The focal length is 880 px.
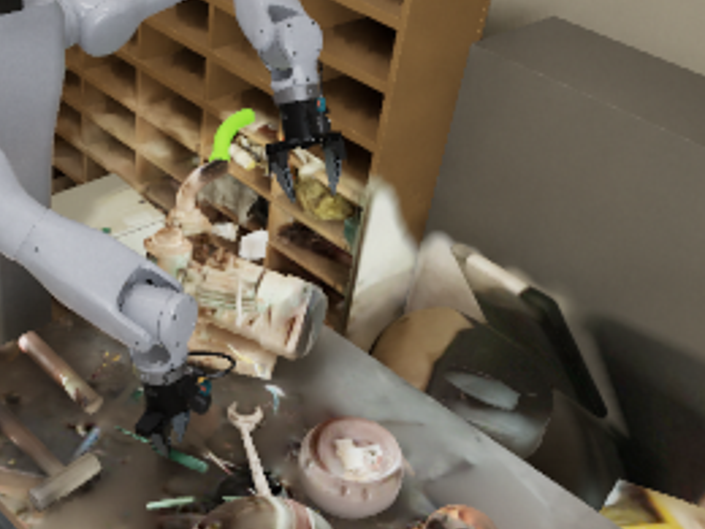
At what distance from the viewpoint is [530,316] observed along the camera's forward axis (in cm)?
201.8

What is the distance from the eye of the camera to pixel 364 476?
129.9cm

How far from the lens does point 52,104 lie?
146.9 centimetres

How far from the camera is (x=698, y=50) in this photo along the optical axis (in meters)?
2.23

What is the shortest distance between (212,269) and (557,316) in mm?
853

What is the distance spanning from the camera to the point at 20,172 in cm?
148.7

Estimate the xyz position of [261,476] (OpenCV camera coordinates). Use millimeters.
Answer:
(-143, 324, 1334)

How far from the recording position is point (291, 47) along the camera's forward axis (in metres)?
1.41

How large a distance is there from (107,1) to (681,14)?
1446 millimetres

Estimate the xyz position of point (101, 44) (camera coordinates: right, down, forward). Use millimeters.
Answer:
(-438, -379, 1500)

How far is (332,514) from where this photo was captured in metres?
1.30

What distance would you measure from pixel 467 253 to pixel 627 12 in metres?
0.79

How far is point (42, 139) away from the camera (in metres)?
1.49

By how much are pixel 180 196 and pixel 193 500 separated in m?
0.51
